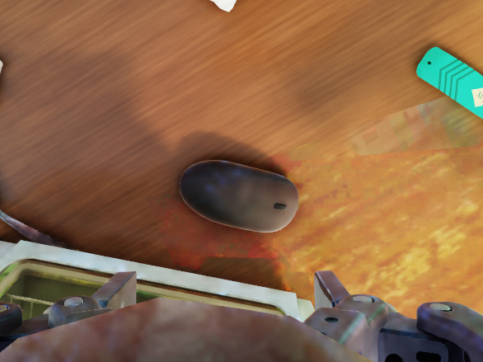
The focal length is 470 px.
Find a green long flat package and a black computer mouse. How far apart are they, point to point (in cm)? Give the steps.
Green long flat package: at (471, 88), depth ≈ 44.7 cm
Black computer mouse: at (218, 189), depth ≈ 45.1 cm
Gap across the image ≈ 25.7 cm
Depth gap = 45.1 − 44.7 = 0.4 cm
Straight-line distance = √(gap across the image² + depth gap²) = √(25.7² + 0.4²) = 25.7 cm
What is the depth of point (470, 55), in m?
0.451
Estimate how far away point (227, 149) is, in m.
0.475
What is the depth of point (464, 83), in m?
0.446
